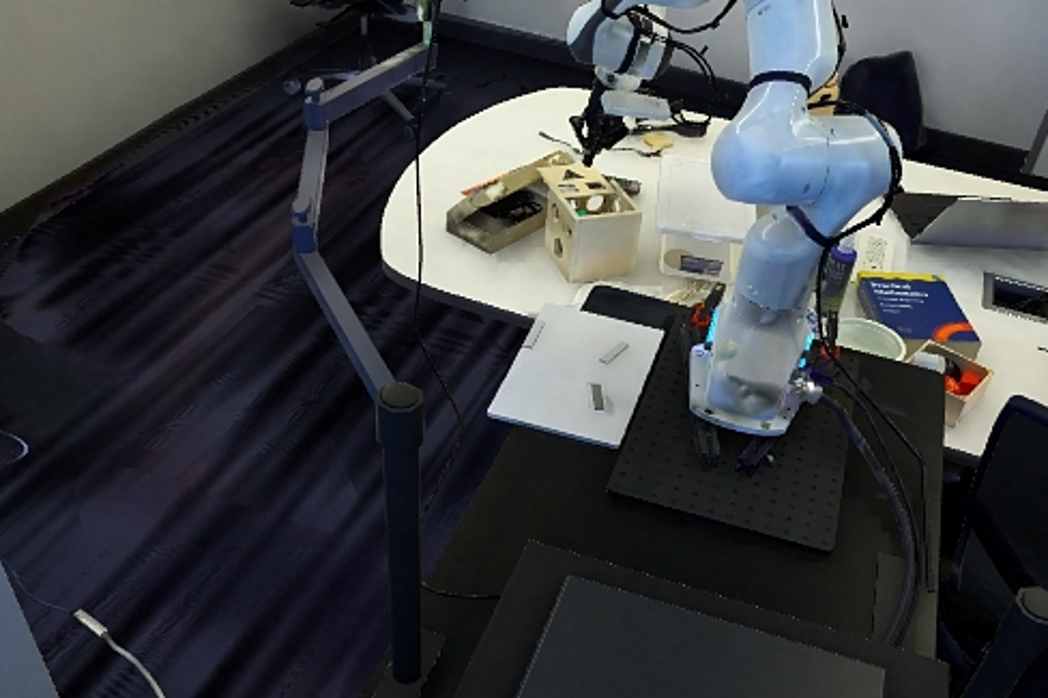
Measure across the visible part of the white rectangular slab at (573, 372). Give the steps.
Physical size ≈ 19.8 cm
Edge pixels: (515, 358), (641, 390)
Apparent size = √((641 − 515)² + (390 − 358)²) = 130 px
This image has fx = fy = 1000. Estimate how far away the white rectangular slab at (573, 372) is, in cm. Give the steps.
Depth = focal length × physical size ÷ apparent size = 1000 × 19.8 ÷ 130 = 152.3 cm
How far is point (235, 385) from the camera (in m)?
2.785
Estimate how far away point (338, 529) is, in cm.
243.4
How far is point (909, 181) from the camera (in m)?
2.520
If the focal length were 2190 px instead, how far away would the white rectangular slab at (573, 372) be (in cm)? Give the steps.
Depth = focal length × physical size ÷ apparent size = 2190 × 19.8 ÷ 130 = 333.6 cm
